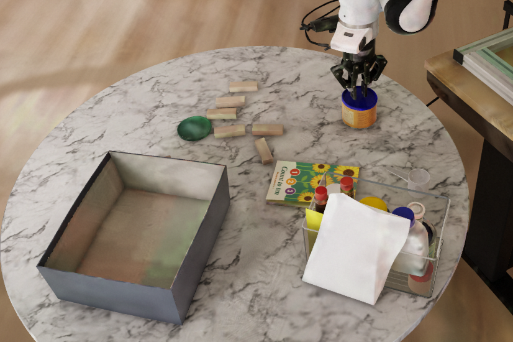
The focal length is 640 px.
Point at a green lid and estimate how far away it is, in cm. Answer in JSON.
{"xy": [197, 127], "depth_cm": 160.7}
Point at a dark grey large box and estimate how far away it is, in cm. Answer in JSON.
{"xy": [174, 219], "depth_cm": 138.8}
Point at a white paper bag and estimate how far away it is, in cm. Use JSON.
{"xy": [347, 264], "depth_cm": 116.9}
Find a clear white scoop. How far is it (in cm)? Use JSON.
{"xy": [417, 183], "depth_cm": 141.8}
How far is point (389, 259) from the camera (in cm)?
114.8
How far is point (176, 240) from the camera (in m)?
1.34
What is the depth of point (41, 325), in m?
1.22
